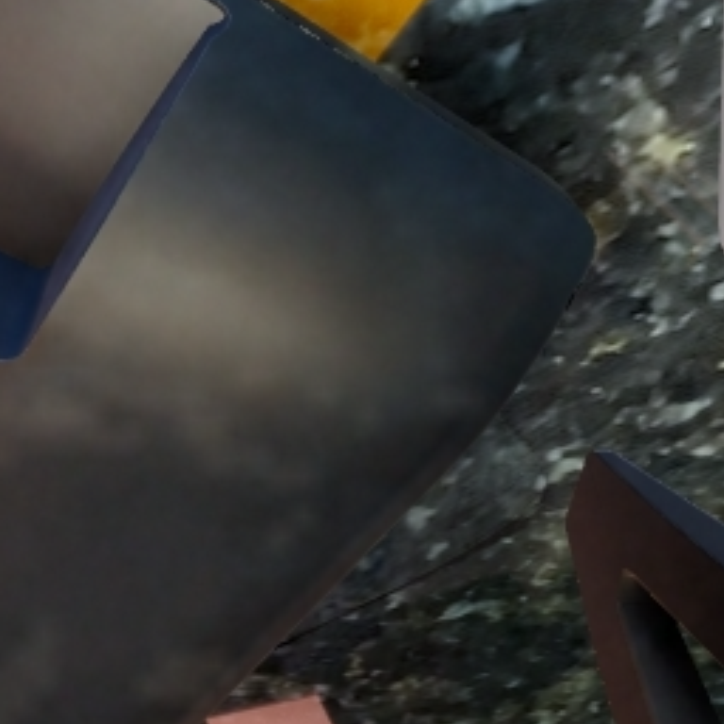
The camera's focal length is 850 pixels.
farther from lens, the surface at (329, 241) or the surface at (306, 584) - The surface at (306, 584).
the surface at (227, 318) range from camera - 5.5in.
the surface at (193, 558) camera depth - 6.7in.
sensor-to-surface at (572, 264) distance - 6.6in.
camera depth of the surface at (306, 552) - 6.9in.
